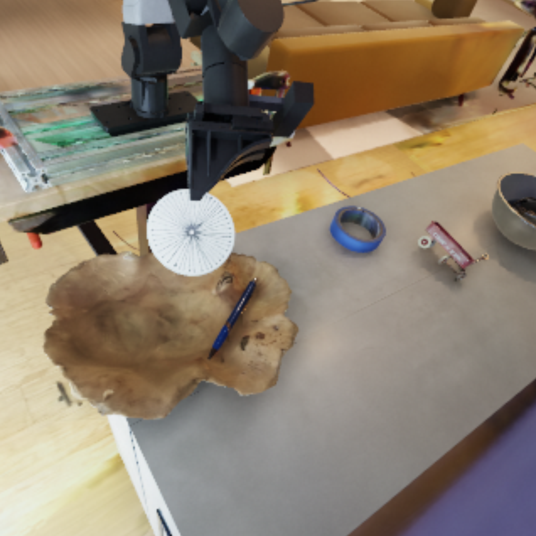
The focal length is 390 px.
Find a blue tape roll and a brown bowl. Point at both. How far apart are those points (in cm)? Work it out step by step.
Blue tape roll: at (378, 231), depth ≈ 70.4 cm
Brown bowl: at (112, 356), depth ≈ 47.1 cm
Difference across the image ≈ 43.9 cm
Depth difference = 70.4 - 47.1 = 23.3 cm
Total distance = √(difference across the image² + depth difference²) = √(43.9² + 23.3²) = 49.7 cm
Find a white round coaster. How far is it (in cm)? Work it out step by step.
Position in the image: (199, 246)
Edges: (146, 232), (233, 232)
Apparent size = 233 - 146 = 87 px
True size ≈ 10.3 cm
Depth = focal length × true size / apparent size = 390 × 10.3 / 87 = 46.2 cm
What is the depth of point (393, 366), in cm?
56.1
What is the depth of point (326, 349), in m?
0.56
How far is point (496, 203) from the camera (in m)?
0.76
